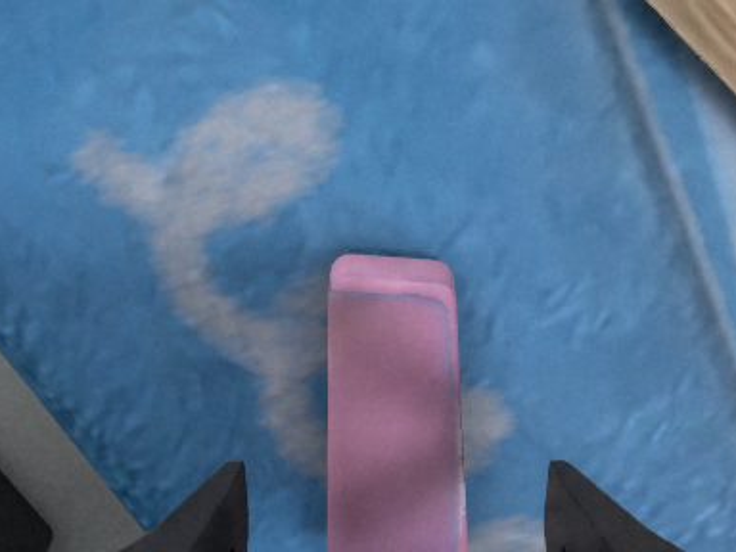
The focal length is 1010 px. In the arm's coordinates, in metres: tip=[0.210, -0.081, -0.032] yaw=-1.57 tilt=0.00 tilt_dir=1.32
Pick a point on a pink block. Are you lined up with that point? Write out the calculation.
Pink block: pixel (393, 315)
Going straight down, the gripper lands at: (395, 433)
Offset right in the picture ≈ -0.001 m
Offset up in the picture ≈ 0.025 m
Picture right, in the arm's axes = (cos(yaw), sin(yaw)) = (cos(-1.57), sin(-1.57)) = (0.001, -1.000)
Picture up, in the arm's axes = (-sin(yaw), cos(yaw)) = (1.000, 0.001)
Move = offset right * picture right + offset up * picture up = -0.001 * (0.001, -1.000) + 0.025 * (1.000, 0.001) = (0.025, 0.001) m
New position = tip + move = (0.210, -0.081) + (0.025, 0.001) = (0.235, -0.080) m
Length of the move = sqrt(0.025^2 + 0.001^2) = 0.025 m
Lined up (within 0.02 m)? 0.025 >= 0.02, so no
